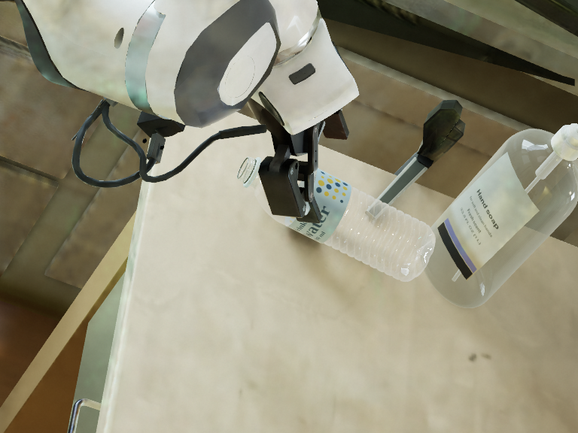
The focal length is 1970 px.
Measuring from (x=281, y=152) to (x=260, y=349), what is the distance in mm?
236

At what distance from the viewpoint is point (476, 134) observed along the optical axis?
7.922 feet

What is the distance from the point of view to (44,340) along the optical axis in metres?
2.773

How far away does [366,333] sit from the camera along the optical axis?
5.992 ft

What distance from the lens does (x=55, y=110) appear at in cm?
245.2

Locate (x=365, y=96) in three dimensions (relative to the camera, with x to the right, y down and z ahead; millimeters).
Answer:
(92, -145, 2382)

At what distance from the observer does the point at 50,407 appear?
2.110 meters

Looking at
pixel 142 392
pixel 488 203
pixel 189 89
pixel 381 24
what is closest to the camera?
pixel 189 89

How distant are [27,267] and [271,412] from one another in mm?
1054

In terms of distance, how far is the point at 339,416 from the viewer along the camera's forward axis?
5.760 ft

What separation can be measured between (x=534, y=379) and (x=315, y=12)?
21.04 inches

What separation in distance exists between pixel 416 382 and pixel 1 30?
0.797m

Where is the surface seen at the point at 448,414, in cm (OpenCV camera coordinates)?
(14.7, 18.3, 181.5)

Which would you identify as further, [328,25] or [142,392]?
[328,25]

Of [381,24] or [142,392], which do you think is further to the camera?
[381,24]

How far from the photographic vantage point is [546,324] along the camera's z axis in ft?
6.363

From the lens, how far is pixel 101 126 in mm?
2481
